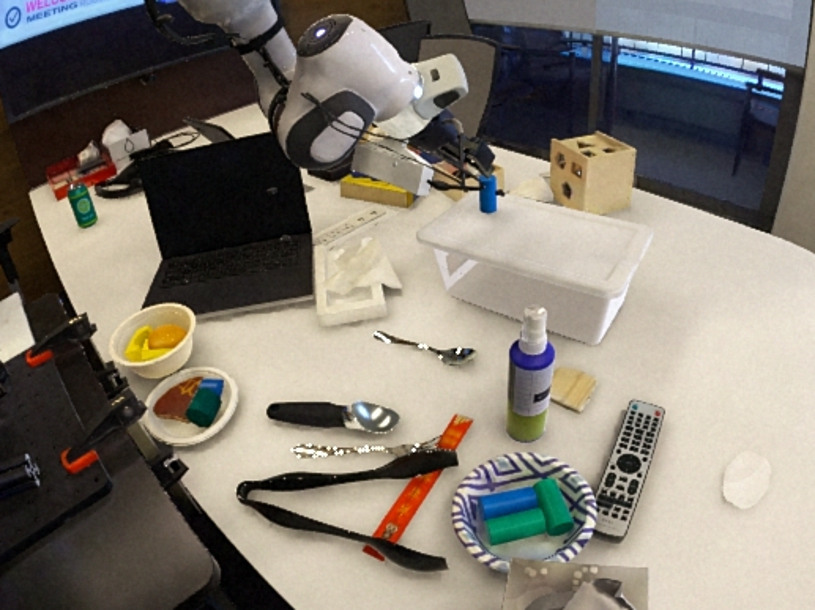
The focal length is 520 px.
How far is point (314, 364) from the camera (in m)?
0.736
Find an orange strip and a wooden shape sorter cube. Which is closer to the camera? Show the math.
Orange strip: pixel (398, 522), depth ≈ 50.4 cm
Wooden shape sorter cube: pixel (601, 175), depth ≈ 103.8 cm
Depths: 50.4 < 103.8
Answer: orange strip
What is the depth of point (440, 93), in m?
0.597
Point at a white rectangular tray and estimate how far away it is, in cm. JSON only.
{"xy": [364, 297], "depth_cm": 86.1}
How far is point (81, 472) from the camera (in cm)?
37.5
